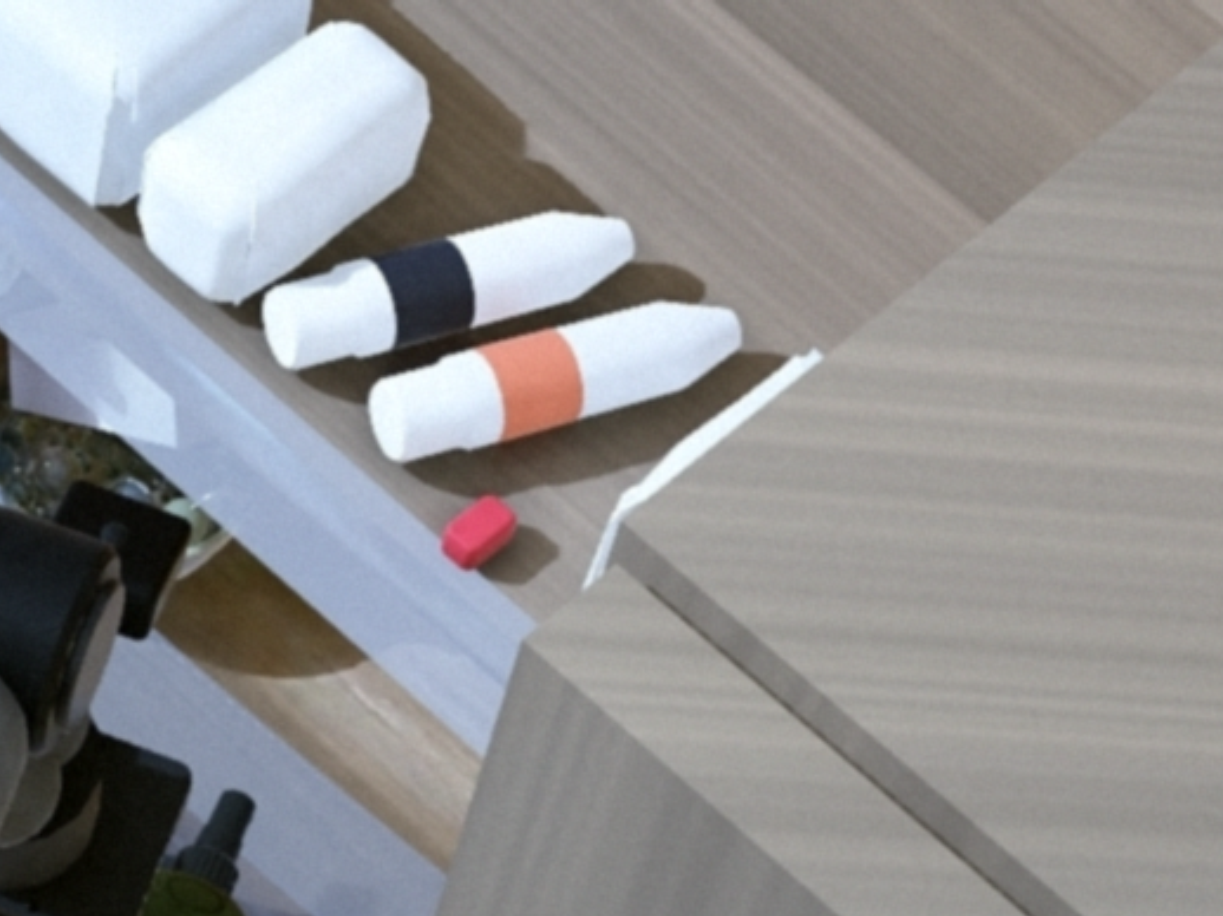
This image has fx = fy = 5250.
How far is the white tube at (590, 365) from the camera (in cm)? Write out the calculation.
True size ≈ 11.2 cm
Edge pixels: (373, 427), (738, 324)
Size in pixels = √((738 - 373)² + (427 - 324)²) = 379 px
Depth = focal length · true size / size in pixels = 5250 · 11.2 / 379 = 155.1 cm
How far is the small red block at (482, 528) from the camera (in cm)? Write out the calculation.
True size ≈ 2.2 cm
Edge pixels: (451, 560), (506, 505)
Size in pixels = √((506 - 451)² + (560 - 505)²) = 78 px
Depth = focal length · true size / size in pixels = 5250 · 2.2 / 78 = 148.1 cm
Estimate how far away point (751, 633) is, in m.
0.66
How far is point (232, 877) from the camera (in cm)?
178.3
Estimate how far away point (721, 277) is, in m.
1.53
